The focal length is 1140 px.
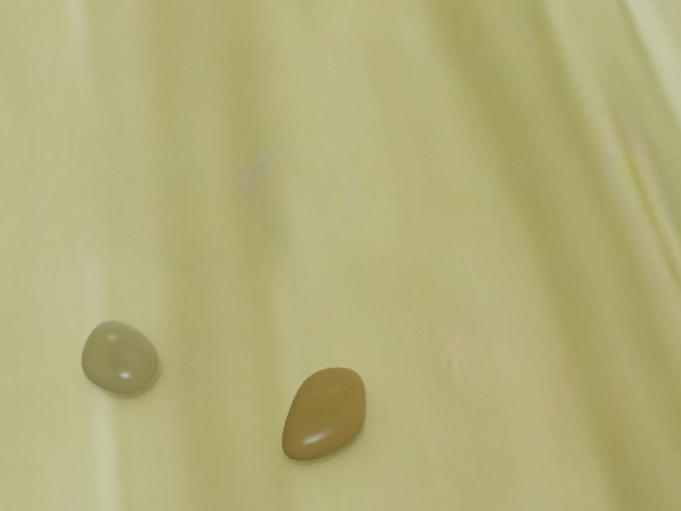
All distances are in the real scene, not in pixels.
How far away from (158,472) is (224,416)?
0.055 feet

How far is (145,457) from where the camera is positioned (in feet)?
0.71

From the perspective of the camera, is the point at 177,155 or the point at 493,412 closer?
the point at 493,412

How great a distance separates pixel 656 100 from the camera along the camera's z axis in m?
0.27

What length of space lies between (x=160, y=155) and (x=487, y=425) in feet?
0.31

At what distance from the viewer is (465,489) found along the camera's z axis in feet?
0.71

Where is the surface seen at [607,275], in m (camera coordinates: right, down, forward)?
(0.057, 0.004, 0.244)

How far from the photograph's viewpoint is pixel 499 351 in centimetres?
23.2

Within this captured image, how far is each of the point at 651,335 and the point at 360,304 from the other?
0.06m

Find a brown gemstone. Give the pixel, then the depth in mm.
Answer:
[313,429], 214 mm

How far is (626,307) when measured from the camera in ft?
0.79

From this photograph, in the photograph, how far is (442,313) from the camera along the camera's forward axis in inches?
9.33

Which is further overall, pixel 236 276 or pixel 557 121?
pixel 557 121

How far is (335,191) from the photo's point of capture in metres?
0.25

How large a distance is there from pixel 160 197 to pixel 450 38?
8.5 cm

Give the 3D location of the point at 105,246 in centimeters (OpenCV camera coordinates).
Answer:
(-5.0, -0.2, 24.2)

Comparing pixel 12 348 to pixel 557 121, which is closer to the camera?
pixel 12 348

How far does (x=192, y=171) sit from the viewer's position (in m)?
0.26
